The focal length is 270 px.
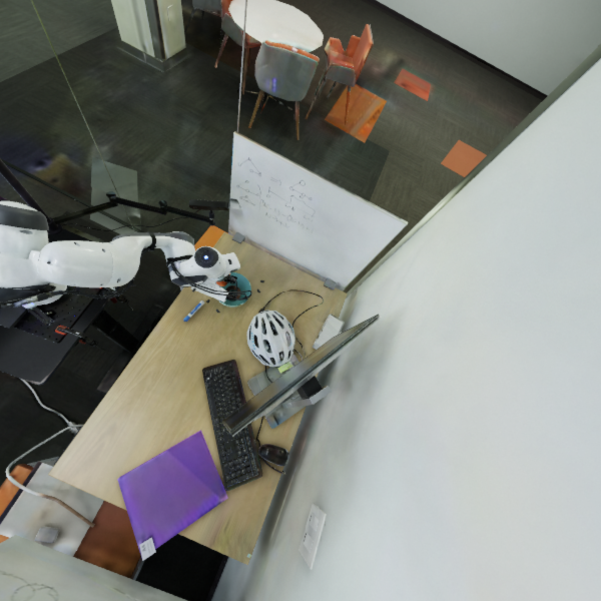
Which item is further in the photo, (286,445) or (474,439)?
(286,445)

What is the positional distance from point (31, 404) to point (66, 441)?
0.992ft

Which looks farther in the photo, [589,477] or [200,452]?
[200,452]

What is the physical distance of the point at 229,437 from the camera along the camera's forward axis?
1.023 m

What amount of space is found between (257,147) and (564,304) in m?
0.961

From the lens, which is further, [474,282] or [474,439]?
[474,282]

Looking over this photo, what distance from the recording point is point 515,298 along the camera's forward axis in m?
0.500

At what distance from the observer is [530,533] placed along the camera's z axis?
32.4 centimetres

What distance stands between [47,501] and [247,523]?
0.761m

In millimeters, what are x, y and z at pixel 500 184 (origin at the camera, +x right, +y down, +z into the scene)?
(530, -309, 720)

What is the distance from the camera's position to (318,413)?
1201 mm

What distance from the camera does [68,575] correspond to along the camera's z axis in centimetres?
79.6

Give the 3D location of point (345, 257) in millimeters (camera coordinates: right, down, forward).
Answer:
(211, -207, 1284)

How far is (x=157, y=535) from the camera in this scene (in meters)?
0.874

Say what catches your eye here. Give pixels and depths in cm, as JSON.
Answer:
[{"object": "black keyboard", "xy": [218, 379], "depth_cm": 109.2}, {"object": "computer monitor", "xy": [276, 395], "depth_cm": 65.6}, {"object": "purple folder", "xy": [182, 478], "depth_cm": 94.9}, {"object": "black computer mouse", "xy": [264, 450], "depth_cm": 103.1}, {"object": "white bike helmet", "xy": [276, 338], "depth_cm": 111.8}]

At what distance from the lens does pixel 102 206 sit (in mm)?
1180

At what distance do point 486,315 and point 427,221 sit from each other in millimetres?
645

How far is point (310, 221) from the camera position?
3.844 feet
